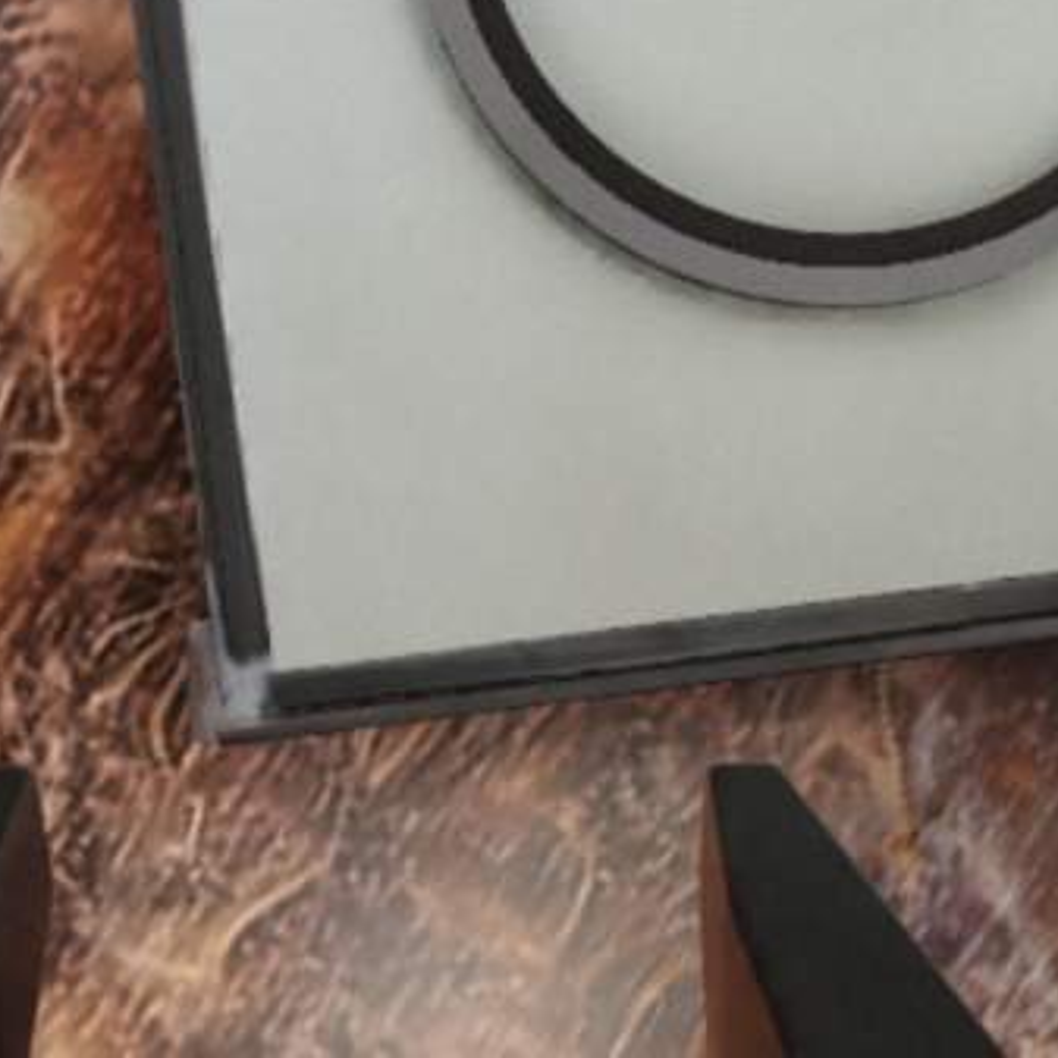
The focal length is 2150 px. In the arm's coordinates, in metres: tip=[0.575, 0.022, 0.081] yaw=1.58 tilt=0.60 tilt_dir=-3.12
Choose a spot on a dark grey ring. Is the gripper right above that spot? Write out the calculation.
Dark grey ring: pixel (679, 240)
Spot straight below the gripper: (448, 694)
Error right in the picture ≈ 0.024 m
Error up in the picture ≈ 0.048 m
Picture right, in the arm's axes = (cos(yaw), sin(yaw)) = (cos(1.58), sin(1.58)) = (-0.009, 1.000)
Picture up, in the arm's axes = (-sin(yaw), cos(yaw)) = (-1.000, -0.009)
Move = error right · picture right + error up · picture up = 0.024 · (-0.009, 1.000) + 0.048 · (-1.000, -0.009) = (-0.048, 0.024) m
Target = tip + move = (0.575, 0.022) + (-0.048, 0.024) = (0.527, 0.046) m
Distance to move = √((-0.048)² + 0.024²) = 0.054 m
Lined up (within 0.02 m)? 0.054 ≥ 0.02, so no
